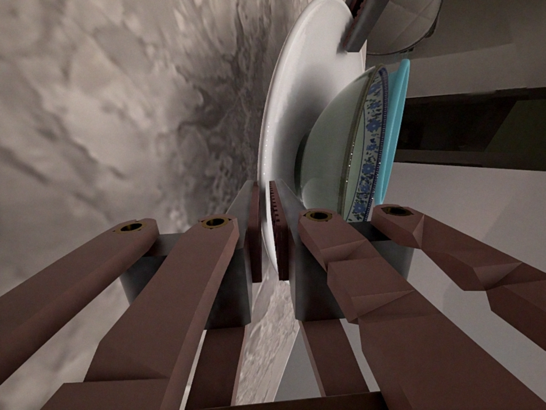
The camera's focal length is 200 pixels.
**Determine whether point (380, 108) or point (280, 273) is closer to the camera.**
That would be point (280, 273).

**Is it more than 10 cm from the camera to point (303, 310)? Return a boolean.**
false

**what's the real distance point (326, 365) to point (511, 404)**
~3.4 cm

**is the green bowl located at (357, 113) more distant from the lens than point (326, 365)
Return a boolean.**
true

**camera to point (511, 404) distance pls**
The depth is 1.4 cm.

